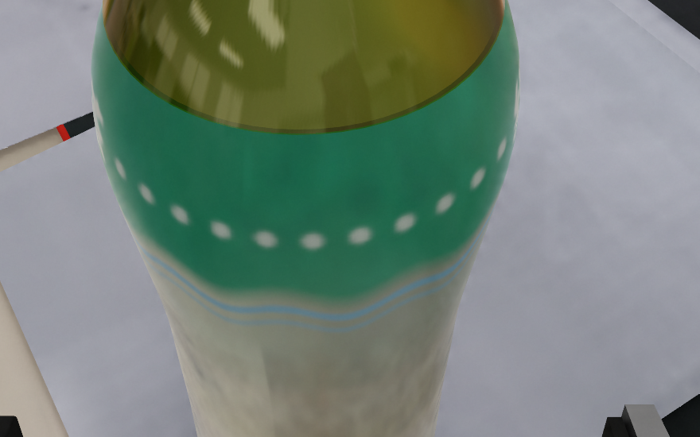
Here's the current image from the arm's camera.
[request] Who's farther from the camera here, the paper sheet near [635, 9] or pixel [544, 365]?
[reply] Farther: the paper sheet near [635, 9]
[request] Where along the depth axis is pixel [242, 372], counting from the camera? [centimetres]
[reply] The camera is 13.1 cm from pixel [242, 372].
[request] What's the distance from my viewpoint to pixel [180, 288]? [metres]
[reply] I'd estimate 0.116 m.
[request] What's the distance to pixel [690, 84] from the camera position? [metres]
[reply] I'd estimate 0.337 m.
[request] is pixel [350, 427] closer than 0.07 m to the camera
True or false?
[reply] False.
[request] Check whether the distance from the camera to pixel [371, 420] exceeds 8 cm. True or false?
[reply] True.
